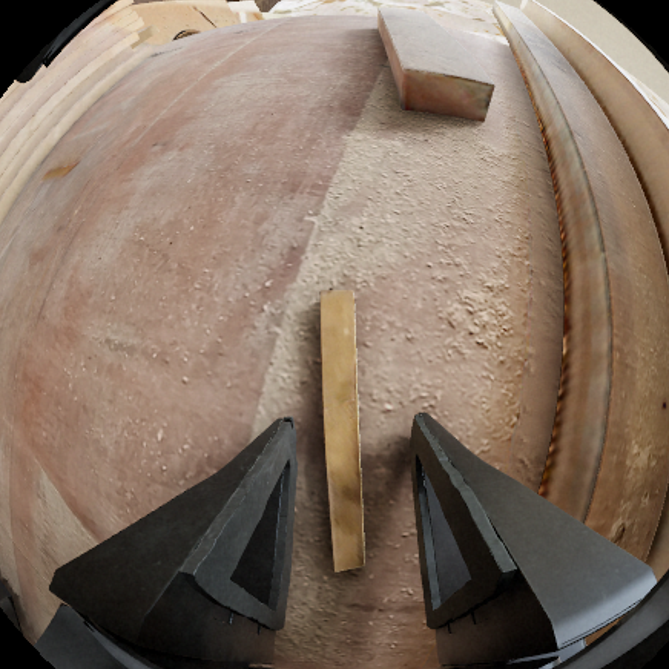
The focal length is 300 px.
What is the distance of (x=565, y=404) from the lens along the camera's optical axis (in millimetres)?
88

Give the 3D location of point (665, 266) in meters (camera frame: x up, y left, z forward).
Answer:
(0.038, -0.161, 0.077)

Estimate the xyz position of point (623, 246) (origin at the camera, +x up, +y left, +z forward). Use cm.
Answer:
(4.1, -12.2, 8.0)

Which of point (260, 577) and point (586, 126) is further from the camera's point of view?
point (586, 126)

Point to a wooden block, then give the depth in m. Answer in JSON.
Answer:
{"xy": [435, 69], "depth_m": 0.117}

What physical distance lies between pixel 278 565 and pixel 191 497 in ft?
0.127

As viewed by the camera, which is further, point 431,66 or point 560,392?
point 431,66

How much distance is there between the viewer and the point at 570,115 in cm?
10.8

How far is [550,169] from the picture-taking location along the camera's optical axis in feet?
0.427

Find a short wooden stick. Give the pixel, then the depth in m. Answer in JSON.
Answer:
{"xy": [344, 390], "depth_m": 0.096}

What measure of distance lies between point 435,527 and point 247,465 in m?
0.054

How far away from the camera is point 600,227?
0.083m

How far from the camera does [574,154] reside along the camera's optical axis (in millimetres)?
101

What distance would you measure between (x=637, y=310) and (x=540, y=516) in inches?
3.96

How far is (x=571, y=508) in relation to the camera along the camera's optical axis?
6.3cm

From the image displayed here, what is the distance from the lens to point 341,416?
3.68 inches

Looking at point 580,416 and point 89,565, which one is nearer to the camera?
point 89,565

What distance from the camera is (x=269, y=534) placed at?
70 mm

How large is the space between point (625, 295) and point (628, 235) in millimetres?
38
